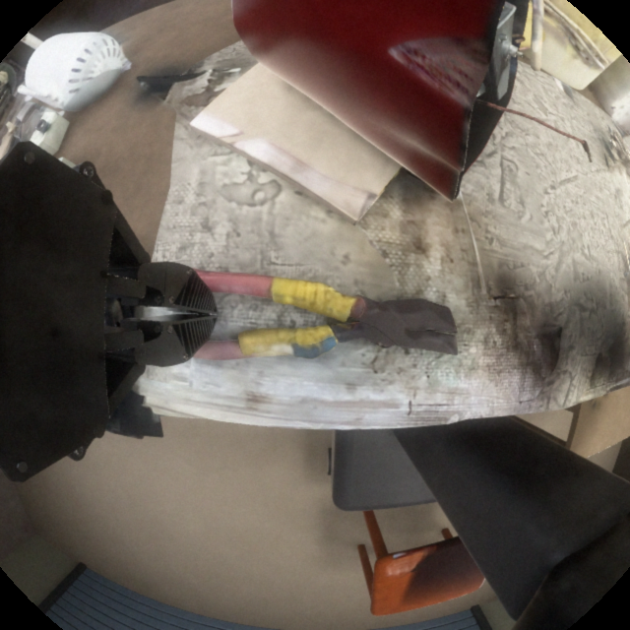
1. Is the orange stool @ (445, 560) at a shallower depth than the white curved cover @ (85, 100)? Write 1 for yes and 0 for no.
0
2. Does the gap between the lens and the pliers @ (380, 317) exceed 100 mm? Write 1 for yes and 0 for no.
1
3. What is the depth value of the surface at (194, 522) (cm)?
Around 92.2 cm.
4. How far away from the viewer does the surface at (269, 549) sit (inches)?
Around 36.2 in.
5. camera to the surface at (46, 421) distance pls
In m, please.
Around 0.043 m.
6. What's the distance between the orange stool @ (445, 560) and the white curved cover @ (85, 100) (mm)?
Around 1206 mm.
